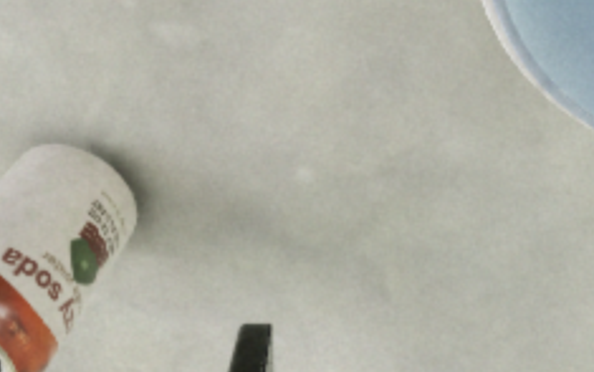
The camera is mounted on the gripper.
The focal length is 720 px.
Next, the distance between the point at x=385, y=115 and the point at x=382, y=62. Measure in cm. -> Roughly 2.5 cm
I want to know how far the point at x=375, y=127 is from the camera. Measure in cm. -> Roughly 32.3 cm
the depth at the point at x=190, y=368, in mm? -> Roughly 447 mm
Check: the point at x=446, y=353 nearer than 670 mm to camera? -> Yes
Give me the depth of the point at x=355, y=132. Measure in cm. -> Roughly 32.7 cm
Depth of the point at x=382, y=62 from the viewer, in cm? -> Roughly 30.5 cm
